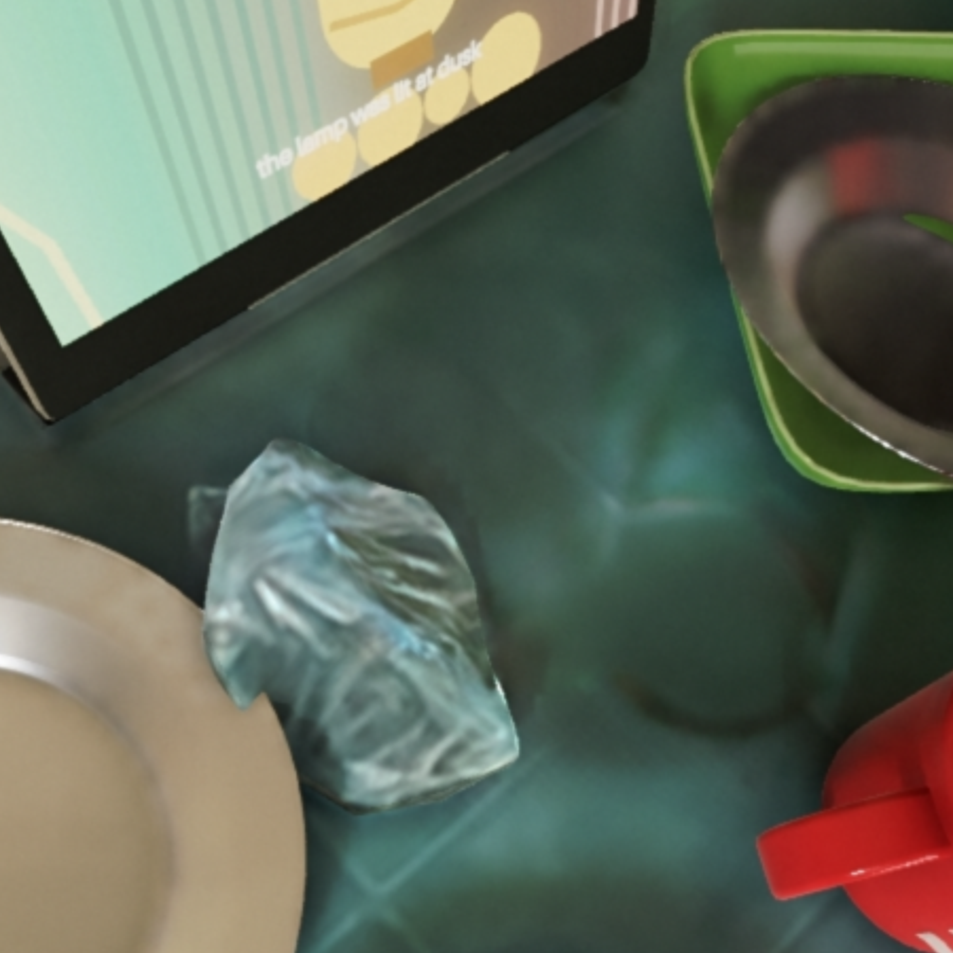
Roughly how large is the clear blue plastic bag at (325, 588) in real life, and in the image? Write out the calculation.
True span ≈ 12.0 cm
Edge pixels: (258, 455), (432, 802)
Apparent span = √((432 − 258)² + (802 − 455)²) = 388 px
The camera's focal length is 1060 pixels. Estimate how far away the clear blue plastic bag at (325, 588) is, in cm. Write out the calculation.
Distance = focal length × true span / apparent span = 1060 × 12.0 / 388 = 32.8 cm
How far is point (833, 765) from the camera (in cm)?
35.1
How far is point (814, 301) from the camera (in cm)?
42.1
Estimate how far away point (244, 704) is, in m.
0.321
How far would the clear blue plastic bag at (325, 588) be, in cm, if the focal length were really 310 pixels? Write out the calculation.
Distance = focal length × true span / apparent span = 310 × 12.0 / 388 = 9.6 cm
